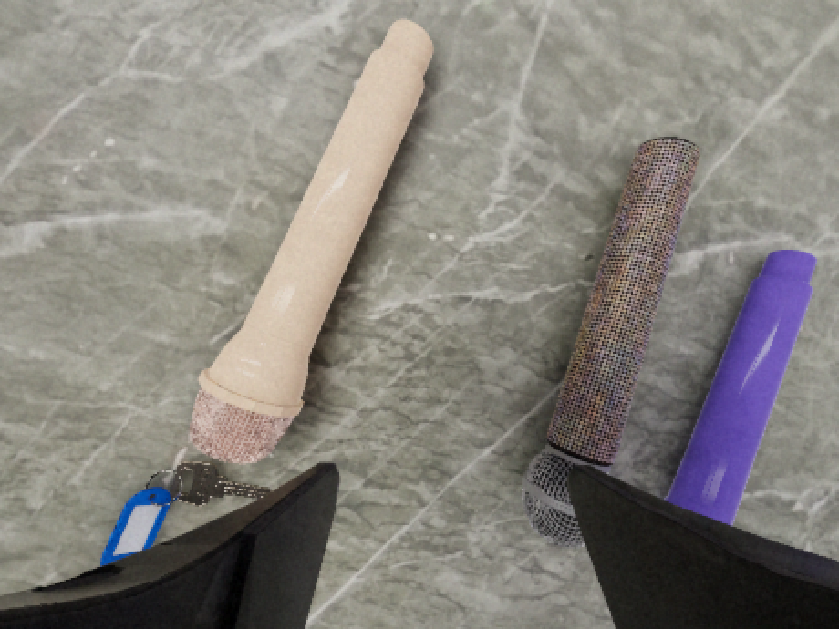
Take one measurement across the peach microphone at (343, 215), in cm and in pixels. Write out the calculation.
Actual span ~ 23.1 cm
Endpoints: (214, 459), (433, 48)
Span in the image = sqrt((433 - 214)**2 + (459 - 48)**2) = 466 px
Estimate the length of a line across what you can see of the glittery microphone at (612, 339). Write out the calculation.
Actual span ~ 23.4 cm
Endpoints: (544, 539), (682, 138)
Span in the image = sqrt((682 - 544)**2 + (539 - 138)**2) = 424 px
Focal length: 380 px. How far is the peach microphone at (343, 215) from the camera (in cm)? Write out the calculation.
Distance = focal length * actual span / span in the image = 380 * 23.1 / 466 = 18.8 cm
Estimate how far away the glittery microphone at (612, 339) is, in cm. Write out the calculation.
Distance = focal length * actual span / span in the image = 380 * 23.4 / 424 = 21.0 cm
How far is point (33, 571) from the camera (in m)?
0.204
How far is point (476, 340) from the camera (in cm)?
23.6
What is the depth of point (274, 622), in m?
0.079
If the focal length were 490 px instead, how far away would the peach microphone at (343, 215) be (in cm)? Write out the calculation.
Distance = focal length * actual span / span in the image = 490 * 23.1 / 466 = 24.3 cm
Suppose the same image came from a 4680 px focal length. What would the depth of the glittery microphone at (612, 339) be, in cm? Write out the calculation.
Distance = focal length * actual span / span in the image = 4680 * 23.4 / 424 = 258.3 cm
